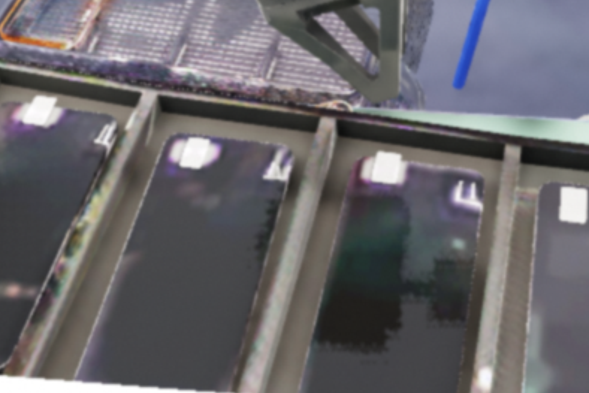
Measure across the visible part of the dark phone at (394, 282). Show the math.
Physical size ≈ 7.4 cm
Endpoints: (326, 273), (470, 292)
Apparent size = √((470 − 326)² + (292 − 273)²) = 145 px
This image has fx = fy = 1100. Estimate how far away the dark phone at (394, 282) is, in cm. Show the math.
Depth = focal length × physical size / apparent size = 1100 × 7.4 / 145 = 56.1 cm
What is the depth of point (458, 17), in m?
2.086
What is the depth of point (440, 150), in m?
0.624
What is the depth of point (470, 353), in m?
0.539
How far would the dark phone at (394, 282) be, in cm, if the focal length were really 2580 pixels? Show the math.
Depth = focal length × physical size / apparent size = 2580 × 7.4 / 145 = 131.7 cm
